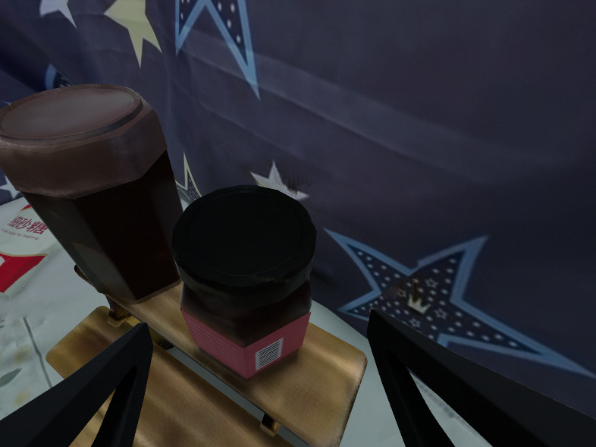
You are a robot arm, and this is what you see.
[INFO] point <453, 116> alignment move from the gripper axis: right 0.11 meters, then up 0.07 meters
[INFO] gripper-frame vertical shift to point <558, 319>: down 0.05 meters
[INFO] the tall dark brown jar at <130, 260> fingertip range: 0.09 meters
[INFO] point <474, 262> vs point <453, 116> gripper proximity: point <453, 116>
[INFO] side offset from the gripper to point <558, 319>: right 0.20 meters
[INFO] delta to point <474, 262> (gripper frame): right 0.16 meters, then down 0.03 meters, then forward 0.08 meters
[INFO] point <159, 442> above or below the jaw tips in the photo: below
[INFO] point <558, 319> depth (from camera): 0.18 meters
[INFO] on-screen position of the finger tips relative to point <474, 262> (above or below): below
